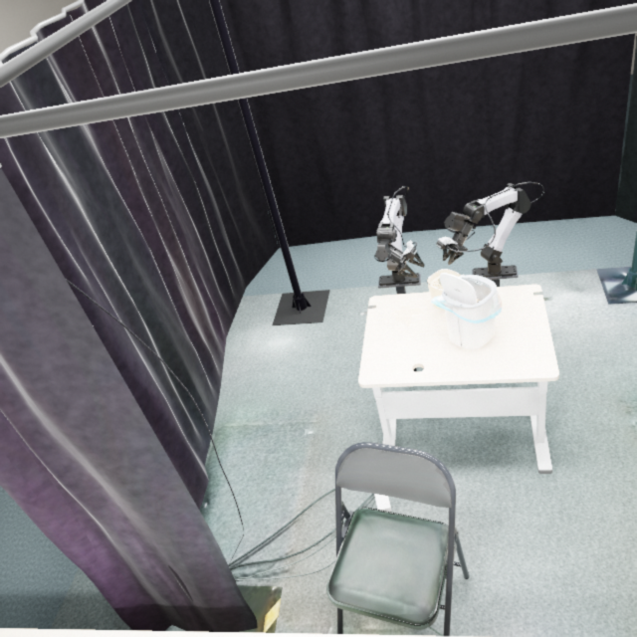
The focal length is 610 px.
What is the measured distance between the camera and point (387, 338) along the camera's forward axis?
8.968 feet

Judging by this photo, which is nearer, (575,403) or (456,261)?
(575,403)

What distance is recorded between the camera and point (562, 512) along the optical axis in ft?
8.557

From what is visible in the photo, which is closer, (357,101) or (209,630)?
(209,630)

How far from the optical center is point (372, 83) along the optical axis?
3.937 metres

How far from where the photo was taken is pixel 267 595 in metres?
2.587

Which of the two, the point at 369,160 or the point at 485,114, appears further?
the point at 369,160

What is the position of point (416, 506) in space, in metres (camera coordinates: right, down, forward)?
(0.449, 0.860, 2.777)

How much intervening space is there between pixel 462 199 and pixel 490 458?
6.892 feet

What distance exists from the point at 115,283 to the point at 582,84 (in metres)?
3.020

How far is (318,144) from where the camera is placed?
165.40 inches

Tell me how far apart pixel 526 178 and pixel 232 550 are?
303.5cm

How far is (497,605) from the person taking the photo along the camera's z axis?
2.366 metres

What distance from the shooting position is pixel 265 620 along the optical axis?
2.504 m

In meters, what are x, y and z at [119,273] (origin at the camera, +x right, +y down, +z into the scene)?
(-0.859, -0.196, 2.620)

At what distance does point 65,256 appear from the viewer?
2.104 meters

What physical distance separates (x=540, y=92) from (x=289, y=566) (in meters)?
3.129
